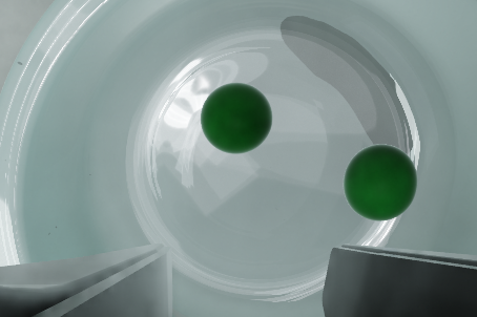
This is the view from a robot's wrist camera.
Jaw opening for the green pretend pill located at (249, 113)?
1.5 cm

Jaw opening for the green ball located at (368, 190)?
1.5 cm

